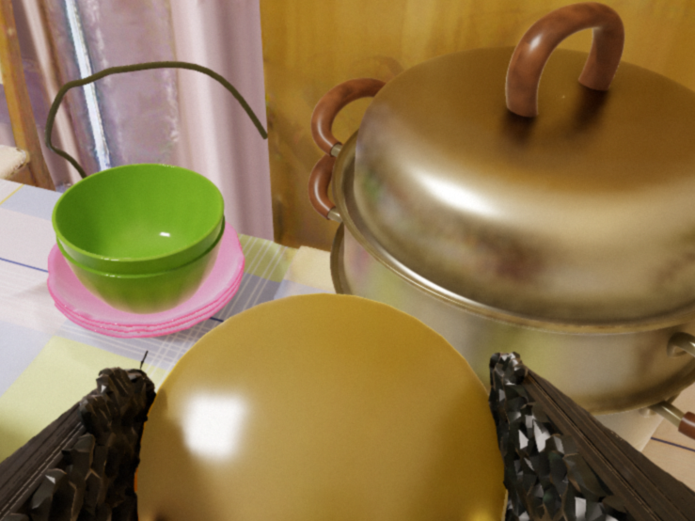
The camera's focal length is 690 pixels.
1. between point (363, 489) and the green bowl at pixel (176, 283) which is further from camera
The green bowl at pixel (176, 283)
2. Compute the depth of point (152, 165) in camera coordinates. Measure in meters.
0.678 m
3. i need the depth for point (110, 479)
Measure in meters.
0.080 m
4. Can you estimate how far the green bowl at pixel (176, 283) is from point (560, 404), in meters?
0.551 m
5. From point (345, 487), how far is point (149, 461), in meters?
0.025 m
